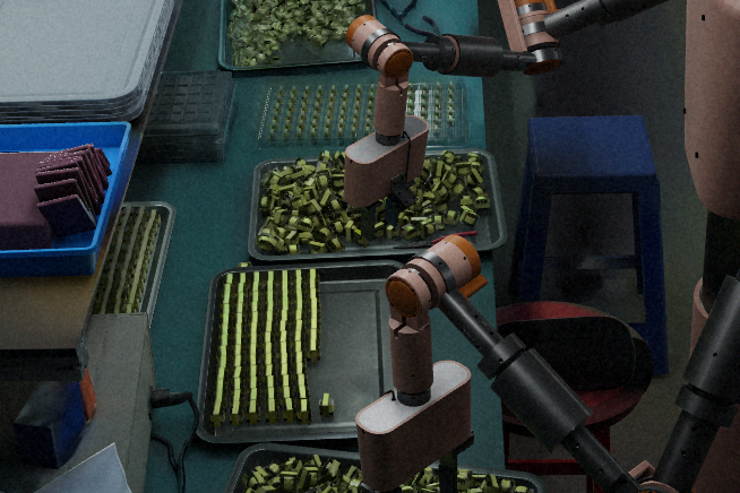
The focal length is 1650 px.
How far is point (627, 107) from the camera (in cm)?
426.8
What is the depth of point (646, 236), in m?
3.19
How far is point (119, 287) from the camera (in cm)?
239.2
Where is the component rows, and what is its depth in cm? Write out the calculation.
Position in the image: (227, 342)
Endpoints: (217, 344), (305, 352)
Size in the image = √((305 - 217)² + (352 - 344)²) = 88 px
True size ≈ 12.4 cm
Distance = focal length · true size / size in the image = 1650 · 12.4 / 88 = 232.5 cm
